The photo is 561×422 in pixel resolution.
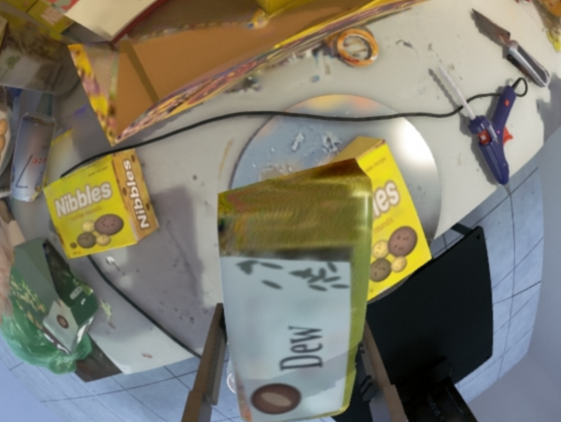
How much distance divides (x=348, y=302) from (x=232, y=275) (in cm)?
5.2

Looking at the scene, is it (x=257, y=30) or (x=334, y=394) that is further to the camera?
(x=257, y=30)

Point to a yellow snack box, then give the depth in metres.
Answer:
(112, 199), 0.202 metres

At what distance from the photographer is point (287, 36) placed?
0.136 metres

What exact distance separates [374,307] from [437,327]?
0.192 m

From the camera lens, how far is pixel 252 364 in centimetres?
10.5

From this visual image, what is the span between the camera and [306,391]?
0.345 ft

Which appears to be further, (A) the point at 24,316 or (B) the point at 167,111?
(A) the point at 24,316

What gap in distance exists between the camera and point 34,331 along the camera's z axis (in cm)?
24.5

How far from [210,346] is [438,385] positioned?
63.1 cm

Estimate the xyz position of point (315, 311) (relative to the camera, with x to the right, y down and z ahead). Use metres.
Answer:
(0.015, 0.043, 0.101)

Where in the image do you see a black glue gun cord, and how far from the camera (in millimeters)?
(297, 115), 234 millimeters

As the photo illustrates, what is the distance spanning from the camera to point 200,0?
12.4 cm

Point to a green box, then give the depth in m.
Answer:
(42,285), 0.220 m

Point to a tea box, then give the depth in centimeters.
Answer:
(274, 313), 10.2 centimeters

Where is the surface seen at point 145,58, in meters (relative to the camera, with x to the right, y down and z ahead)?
(-0.094, -0.108, 0.133)

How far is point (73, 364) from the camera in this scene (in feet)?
1.026

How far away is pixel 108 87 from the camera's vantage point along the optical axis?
0.120 m

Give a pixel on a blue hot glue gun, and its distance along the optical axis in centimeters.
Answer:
[477,125], 22.4 centimeters

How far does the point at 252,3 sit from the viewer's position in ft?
0.419

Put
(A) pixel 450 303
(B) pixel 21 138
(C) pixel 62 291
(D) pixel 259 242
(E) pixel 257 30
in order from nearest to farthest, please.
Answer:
(D) pixel 259 242
(E) pixel 257 30
(B) pixel 21 138
(C) pixel 62 291
(A) pixel 450 303

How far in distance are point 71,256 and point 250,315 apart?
252mm
